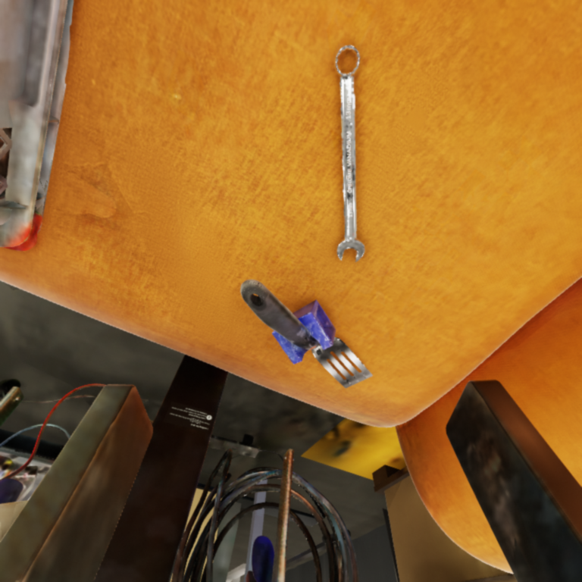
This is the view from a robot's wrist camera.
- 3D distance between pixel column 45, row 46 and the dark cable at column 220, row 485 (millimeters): 405
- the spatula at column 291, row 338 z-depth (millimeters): 287
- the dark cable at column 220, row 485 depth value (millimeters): 314
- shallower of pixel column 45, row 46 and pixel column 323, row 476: pixel column 45, row 46
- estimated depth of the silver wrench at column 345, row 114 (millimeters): 229
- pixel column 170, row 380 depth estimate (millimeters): 1092
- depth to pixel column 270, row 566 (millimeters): 290
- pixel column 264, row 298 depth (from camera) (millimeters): 254
